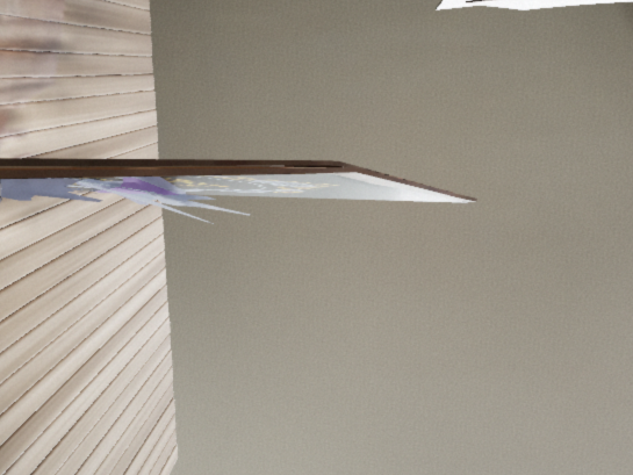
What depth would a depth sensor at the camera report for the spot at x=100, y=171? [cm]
Roughly 20 cm
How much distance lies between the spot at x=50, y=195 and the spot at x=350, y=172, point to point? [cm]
Roughly 10 cm
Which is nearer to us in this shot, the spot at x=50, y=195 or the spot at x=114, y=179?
The spot at x=50, y=195
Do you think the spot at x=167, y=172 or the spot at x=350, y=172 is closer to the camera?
The spot at x=167, y=172
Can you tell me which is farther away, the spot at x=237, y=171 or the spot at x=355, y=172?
The spot at x=355, y=172
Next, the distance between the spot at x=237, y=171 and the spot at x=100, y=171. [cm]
Roughly 5 cm
